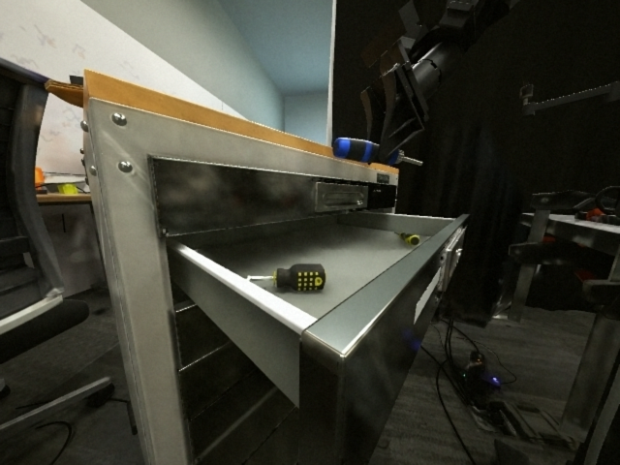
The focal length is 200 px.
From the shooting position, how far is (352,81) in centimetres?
104.9

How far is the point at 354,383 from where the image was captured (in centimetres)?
6.3

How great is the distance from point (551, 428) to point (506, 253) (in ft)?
2.784

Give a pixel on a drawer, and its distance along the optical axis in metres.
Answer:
(210,197), 0.211 metres

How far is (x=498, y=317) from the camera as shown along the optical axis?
1.323 metres

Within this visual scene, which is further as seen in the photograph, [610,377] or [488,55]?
[488,55]

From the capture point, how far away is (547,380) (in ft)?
2.860

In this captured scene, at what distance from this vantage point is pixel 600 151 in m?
1.112

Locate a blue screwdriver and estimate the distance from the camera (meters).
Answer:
[364,155], 0.314 meters

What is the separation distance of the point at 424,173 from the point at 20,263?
5.123ft

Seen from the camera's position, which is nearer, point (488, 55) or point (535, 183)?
point (488, 55)

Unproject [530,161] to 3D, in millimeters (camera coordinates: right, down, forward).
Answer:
(1250, -404, 1112)

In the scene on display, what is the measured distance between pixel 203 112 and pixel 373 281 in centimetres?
23.3

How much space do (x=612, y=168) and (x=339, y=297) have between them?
1.921m

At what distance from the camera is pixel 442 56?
0.306 m

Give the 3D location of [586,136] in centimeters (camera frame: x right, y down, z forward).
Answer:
(158.8, -55.3, 112.5)

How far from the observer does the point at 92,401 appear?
2.389 feet

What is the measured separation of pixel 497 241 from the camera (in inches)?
46.74

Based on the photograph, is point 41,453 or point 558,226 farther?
point 41,453
